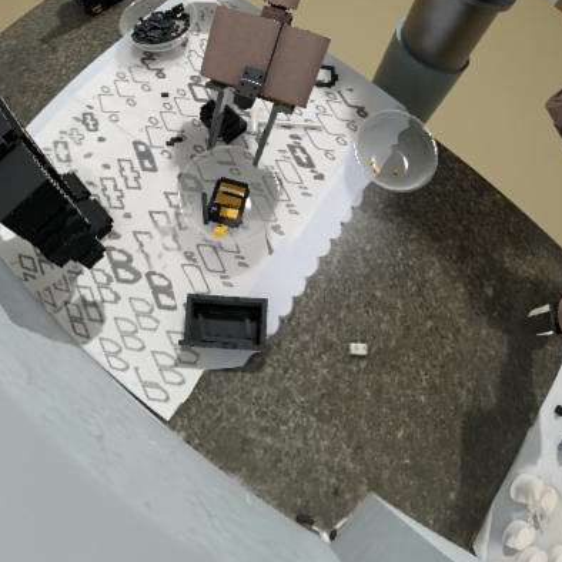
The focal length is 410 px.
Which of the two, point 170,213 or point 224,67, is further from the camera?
point 170,213

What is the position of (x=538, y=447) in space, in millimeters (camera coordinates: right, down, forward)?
(452, 316, 591)

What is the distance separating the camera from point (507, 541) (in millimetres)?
539

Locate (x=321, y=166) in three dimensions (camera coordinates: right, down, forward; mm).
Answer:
(68, -188, 648)

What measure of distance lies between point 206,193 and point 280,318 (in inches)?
8.67

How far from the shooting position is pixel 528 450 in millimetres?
588

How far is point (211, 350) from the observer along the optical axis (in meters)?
0.572

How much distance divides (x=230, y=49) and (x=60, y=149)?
0.368m

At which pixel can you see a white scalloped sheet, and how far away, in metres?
(323,221), 0.629 metres

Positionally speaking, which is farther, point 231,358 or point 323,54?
point 231,358

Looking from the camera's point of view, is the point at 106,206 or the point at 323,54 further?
the point at 106,206

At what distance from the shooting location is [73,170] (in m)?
0.598

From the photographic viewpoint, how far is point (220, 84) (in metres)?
0.480

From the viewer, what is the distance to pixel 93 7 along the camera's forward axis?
63.7 cm

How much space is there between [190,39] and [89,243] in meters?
0.501

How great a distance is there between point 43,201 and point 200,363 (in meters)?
0.327

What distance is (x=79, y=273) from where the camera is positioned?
1.868ft

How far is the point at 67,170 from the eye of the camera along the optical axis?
0.597 meters
